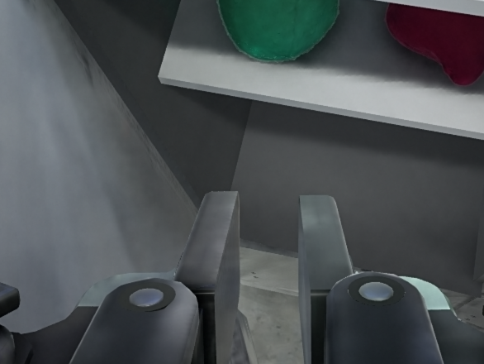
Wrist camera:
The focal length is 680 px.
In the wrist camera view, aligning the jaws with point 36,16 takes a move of 3.1 inches left and 1.2 inches up.
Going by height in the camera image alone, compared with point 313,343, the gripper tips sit higher.
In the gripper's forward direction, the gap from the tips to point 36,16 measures 4.1 inches.
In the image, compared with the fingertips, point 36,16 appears higher.
